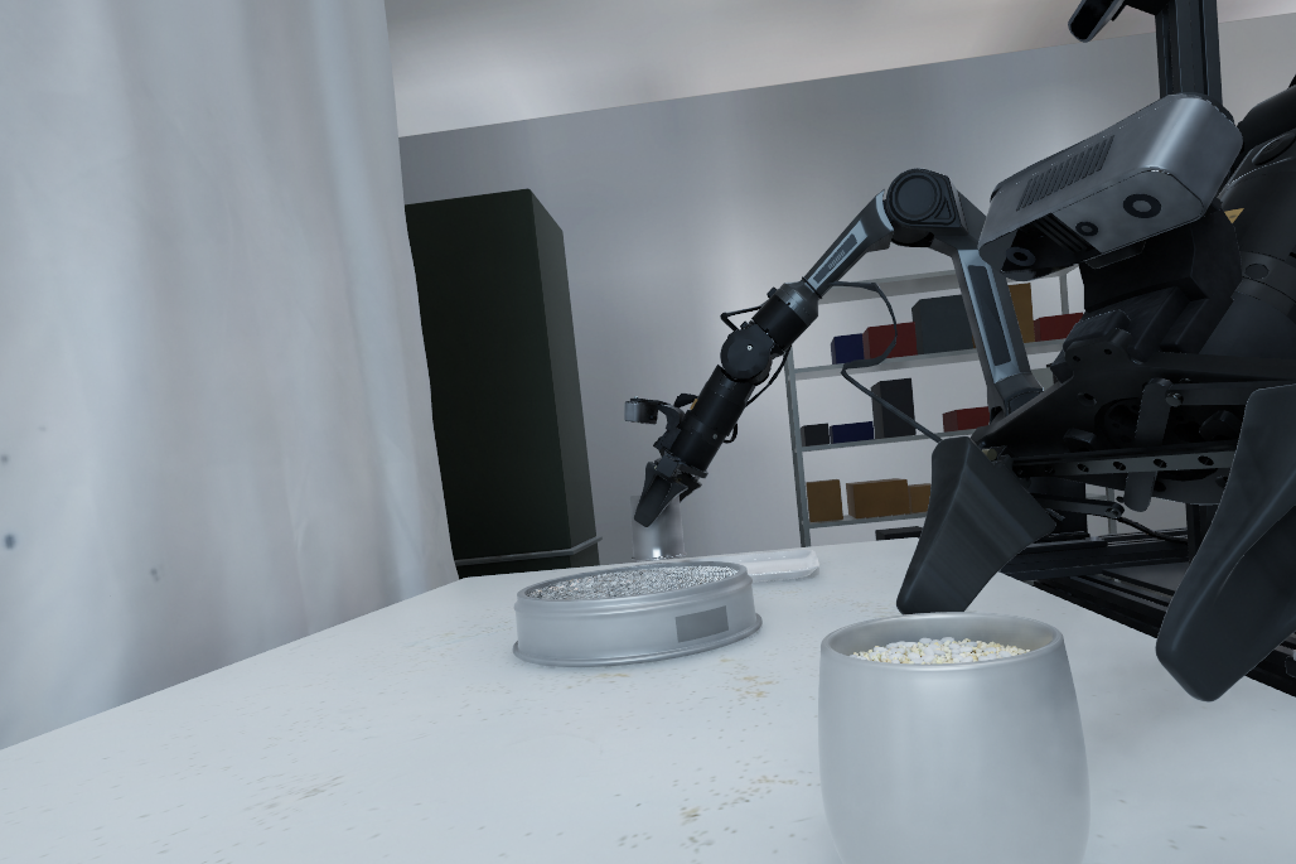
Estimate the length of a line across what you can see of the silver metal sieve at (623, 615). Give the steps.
Physical size ≈ 18.6 cm
Edge pixels: (517, 629), (753, 599)
Apparent size = √((753 − 517)² + (629 − 599)²) = 238 px
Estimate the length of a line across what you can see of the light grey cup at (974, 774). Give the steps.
Physical size ≈ 7.1 cm
Edge pixels: (820, 784), (1087, 767)
Apparent size = √((1087 − 820)² + (784 − 767)²) = 268 px
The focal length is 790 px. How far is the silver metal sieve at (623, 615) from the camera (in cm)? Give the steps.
Distance = focal length × physical size / apparent size = 790 × 18.6 / 238 = 61.7 cm
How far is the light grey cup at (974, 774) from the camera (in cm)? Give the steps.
Distance = focal length × physical size / apparent size = 790 × 7.1 / 268 = 20.9 cm
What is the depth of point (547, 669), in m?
0.577
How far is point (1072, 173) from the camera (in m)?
0.228
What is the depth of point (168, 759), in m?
0.450
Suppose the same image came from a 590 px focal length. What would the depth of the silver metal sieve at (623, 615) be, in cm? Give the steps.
Distance = focal length × physical size / apparent size = 590 × 18.6 / 238 = 46.1 cm
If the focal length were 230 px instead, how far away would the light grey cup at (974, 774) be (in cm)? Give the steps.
Distance = focal length × physical size / apparent size = 230 × 7.1 / 268 = 6.1 cm
